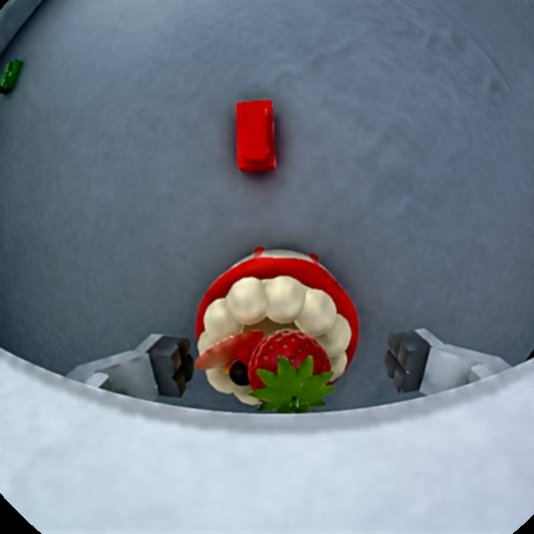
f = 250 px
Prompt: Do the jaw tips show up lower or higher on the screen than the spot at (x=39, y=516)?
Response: The jaw tips are higher in the frame.

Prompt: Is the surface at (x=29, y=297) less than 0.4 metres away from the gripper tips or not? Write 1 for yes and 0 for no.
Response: 1

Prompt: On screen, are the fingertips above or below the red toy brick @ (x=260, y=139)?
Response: The fingertips appear below the red toy brick @ (x=260, y=139) in the 2D image.

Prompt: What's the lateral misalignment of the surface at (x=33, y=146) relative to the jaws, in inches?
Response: 7.1 inches left or so.

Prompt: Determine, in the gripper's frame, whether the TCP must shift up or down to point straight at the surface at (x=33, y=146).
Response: Shift up.

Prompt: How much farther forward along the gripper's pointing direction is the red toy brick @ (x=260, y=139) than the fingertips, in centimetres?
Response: 1.9 centimetres more.

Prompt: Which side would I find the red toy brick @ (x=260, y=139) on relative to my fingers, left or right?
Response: The red toy brick @ (x=260, y=139)? left.

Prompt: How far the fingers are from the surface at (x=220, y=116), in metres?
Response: 0.111 metres.

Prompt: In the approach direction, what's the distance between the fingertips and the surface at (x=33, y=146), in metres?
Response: Estimated 0.033 metres.

